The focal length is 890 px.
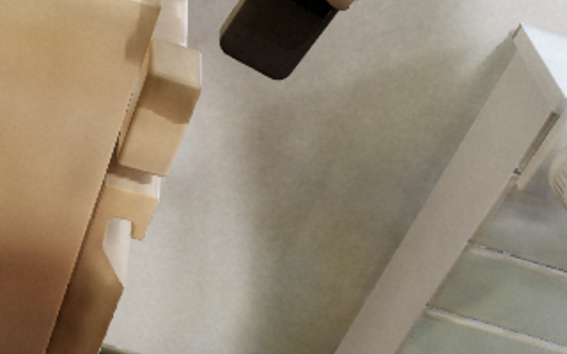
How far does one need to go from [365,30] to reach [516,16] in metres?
0.125

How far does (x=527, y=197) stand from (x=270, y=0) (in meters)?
0.543

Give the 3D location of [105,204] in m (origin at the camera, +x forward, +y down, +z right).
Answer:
(0.291, 0.009, -0.059)

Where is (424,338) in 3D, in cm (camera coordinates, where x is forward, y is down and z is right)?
(81.5, 14.5, 12.4)

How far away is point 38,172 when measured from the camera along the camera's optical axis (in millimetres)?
278

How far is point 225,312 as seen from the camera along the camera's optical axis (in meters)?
0.965

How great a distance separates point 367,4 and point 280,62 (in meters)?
0.551

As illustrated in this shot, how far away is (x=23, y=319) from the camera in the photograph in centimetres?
31.5

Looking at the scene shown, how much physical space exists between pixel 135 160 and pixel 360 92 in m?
0.553

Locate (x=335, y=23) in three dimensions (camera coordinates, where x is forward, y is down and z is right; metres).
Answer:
(0.778, -0.132, 0.044)

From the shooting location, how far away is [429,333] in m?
0.811

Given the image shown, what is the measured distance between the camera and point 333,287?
3.111 feet

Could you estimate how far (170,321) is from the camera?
0.971m

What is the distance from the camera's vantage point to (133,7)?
247 millimetres

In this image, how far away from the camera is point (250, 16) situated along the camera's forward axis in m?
0.227

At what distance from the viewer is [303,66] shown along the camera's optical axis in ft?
2.625
